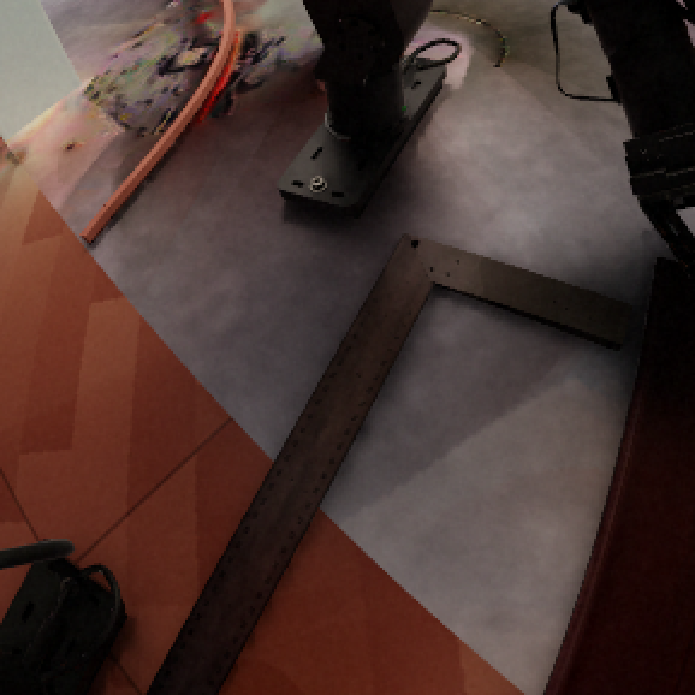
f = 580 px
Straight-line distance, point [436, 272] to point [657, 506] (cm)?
20.8cm

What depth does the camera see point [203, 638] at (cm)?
29.9cm

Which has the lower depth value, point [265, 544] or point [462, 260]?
point [265, 544]

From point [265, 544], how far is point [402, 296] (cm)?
18.2cm

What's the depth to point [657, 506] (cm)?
28.8cm

